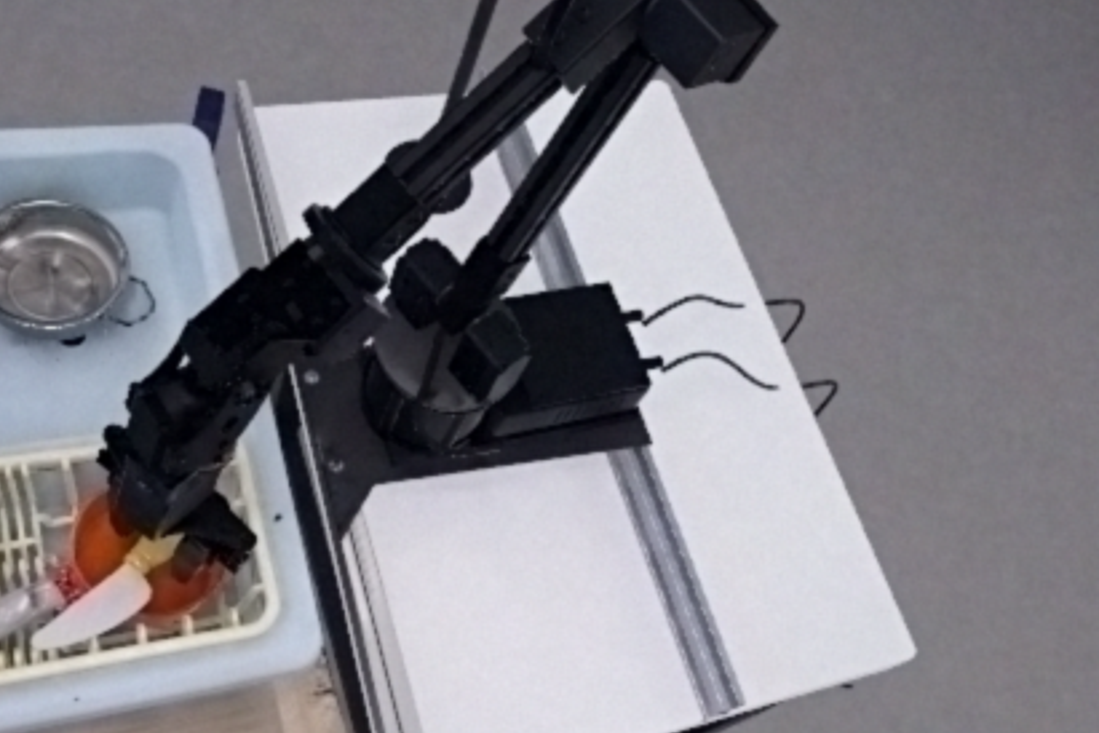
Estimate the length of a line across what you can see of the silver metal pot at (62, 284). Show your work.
Physical size ≈ 10.1 cm
Edge pixels: (40, 198), (53, 342)
Apparent size = √((53 − 40)² + (342 − 198)²) = 145 px
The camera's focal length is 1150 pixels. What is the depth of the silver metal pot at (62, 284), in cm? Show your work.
Depth = focal length × physical size ÷ apparent size = 1150 × 10.1 ÷ 145 = 80.1 cm
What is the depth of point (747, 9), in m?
0.499
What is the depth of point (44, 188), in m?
0.781
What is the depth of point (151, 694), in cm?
63.2
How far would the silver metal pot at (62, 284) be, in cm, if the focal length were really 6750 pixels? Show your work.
Depth = focal length × physical size ÷ apparent size = 6750 × 10.1 ÷ 145 = 470.2 cm
